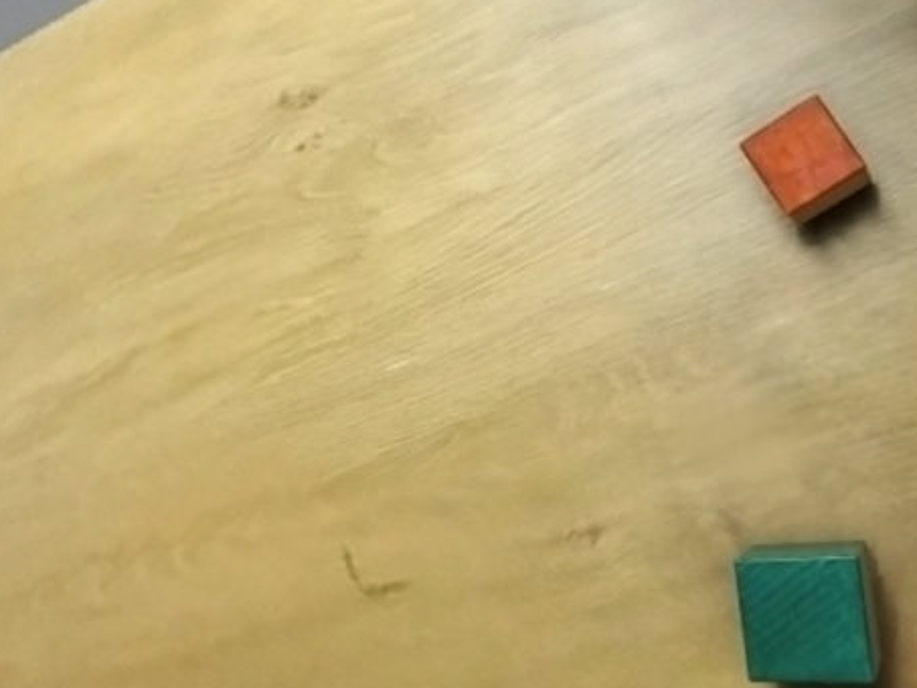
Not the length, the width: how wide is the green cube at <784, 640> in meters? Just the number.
0.059
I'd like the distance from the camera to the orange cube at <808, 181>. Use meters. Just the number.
0.503
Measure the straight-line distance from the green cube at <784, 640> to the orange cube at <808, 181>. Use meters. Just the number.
0.192
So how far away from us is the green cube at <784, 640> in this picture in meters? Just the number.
0.482
